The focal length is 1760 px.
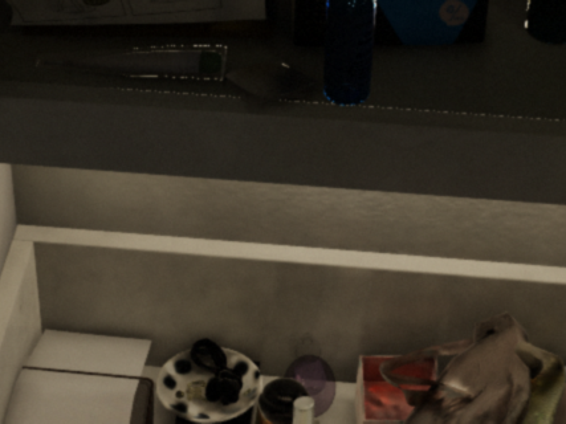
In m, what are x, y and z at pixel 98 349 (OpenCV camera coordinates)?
(-0.176, 0.131, 1.677)

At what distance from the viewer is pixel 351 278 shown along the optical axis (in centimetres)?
163.2

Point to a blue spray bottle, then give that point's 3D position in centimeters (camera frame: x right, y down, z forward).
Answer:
(355,68), at (4.8, -9.4, 114.9)

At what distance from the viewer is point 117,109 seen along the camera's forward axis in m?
1.169

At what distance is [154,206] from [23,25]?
16.92 inches

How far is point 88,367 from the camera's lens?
1.641m

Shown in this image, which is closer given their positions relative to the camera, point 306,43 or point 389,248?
point 306,43

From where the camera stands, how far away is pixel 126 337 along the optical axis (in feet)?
5.610

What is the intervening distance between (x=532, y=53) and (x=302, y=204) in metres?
0.429

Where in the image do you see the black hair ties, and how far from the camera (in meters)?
(224,380), 1.643 meters

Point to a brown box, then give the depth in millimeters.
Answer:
(143, 403), 1642 millimeters

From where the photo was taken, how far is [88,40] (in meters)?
1.223

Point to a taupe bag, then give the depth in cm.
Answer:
(501, 390), 149.5 cm

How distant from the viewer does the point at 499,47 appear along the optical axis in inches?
48.34

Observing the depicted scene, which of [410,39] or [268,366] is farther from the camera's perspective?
[268,366]

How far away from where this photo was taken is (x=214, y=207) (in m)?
1.622

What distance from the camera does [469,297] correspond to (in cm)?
163.4

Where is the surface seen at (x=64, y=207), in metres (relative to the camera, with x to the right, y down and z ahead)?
(-0.204, -0.004, 1.639)

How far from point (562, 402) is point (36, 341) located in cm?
50.1

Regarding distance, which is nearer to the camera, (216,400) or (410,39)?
(410,39)

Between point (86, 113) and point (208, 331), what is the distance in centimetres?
55.5
